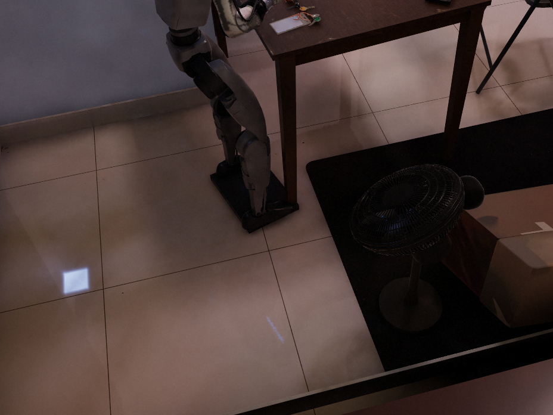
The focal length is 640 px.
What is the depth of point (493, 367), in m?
1.99
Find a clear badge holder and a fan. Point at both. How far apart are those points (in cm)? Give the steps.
Clear badge holder: pixel (292, 24), depth: about 200.2 cm
Fan: pixel (436, 211), depth: about 173.5 cm
Difference across the image: about 69.3 cm
Depth difference = 200.2 - 173.5 = 26.7 cm
Straight-line distance = sqrt(difference across the image^2 + depth difference^2) = sqrt(69.3^2 + 26.7^2) = 74.3 cm
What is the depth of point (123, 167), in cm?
267.5
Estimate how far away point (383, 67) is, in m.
3.03
